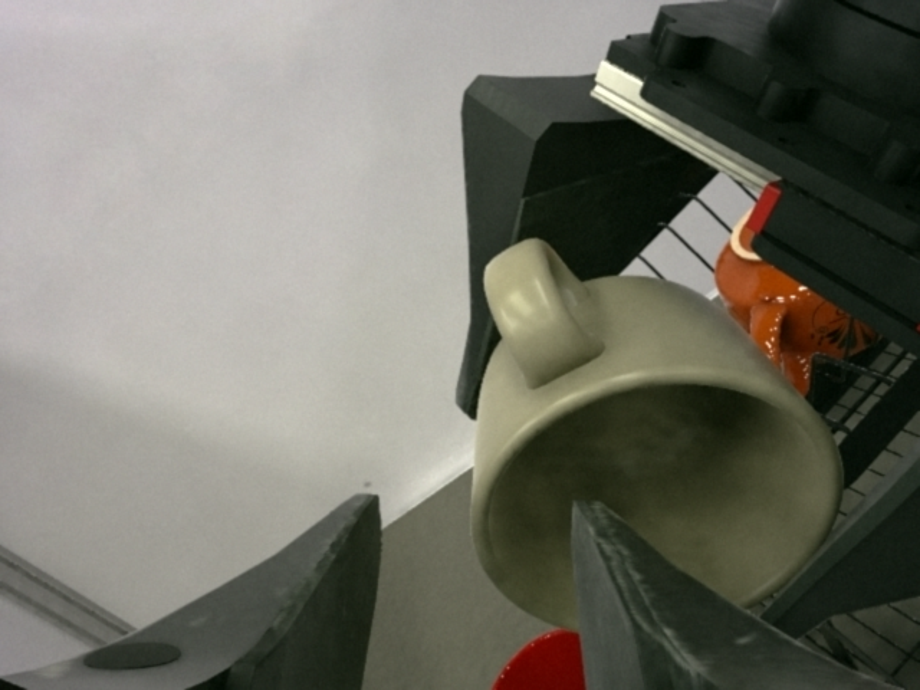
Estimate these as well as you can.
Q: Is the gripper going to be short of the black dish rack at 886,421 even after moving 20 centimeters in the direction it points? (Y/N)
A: N
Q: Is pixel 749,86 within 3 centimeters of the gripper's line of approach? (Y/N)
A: N
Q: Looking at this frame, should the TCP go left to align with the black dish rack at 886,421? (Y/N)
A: N
